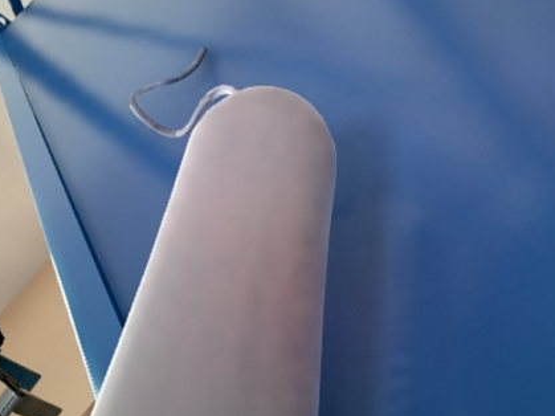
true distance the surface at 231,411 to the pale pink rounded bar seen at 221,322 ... 19 millimeters
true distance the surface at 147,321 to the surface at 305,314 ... 35 millimeters
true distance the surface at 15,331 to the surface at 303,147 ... 1679 millimeters
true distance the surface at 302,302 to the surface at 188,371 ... 32 millimeters
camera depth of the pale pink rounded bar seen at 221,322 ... 161 millimeters
